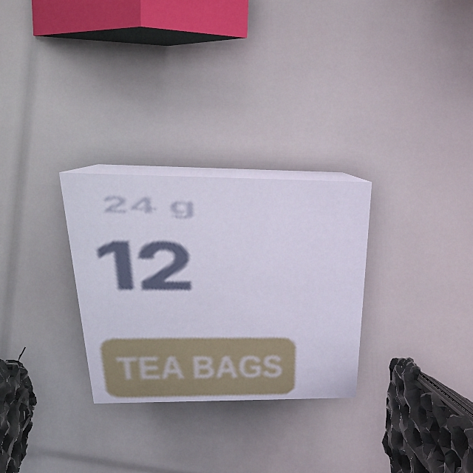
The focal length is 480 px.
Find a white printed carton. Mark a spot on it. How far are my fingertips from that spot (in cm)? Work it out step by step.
Where the fingertips would meet: pixel (209, 385), depth: about 9.8 cm
White printed carton: pixel (229, 238), depth: about 8.7 cm
Ahead = object depth - fingertip depth = 8.7 - 9.8 = -1.1 cm
Right of the fingertips: about 0.4 cm
Down from the fingertips: about -3.0 cm
Total distance = sqrt(ahead^2 + right^2 + down^2) = sqrt((-1.1)^2 + 0.4^2 + (-3.0)^2) = 3.2 cm
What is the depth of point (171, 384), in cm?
9.3
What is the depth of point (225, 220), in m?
0.086
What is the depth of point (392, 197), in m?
0.114
